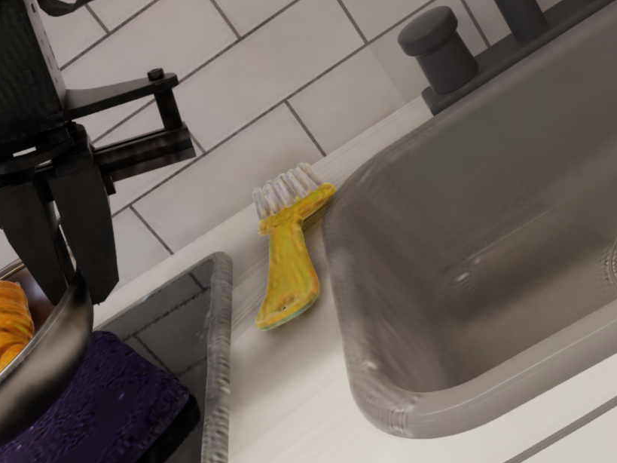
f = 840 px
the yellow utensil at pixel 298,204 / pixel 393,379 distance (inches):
4.7
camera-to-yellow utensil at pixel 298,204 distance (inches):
14.2
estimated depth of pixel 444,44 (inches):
14.5
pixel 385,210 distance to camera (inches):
14.7
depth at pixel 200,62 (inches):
15.8
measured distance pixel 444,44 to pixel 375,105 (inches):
2.4
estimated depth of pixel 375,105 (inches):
16.5
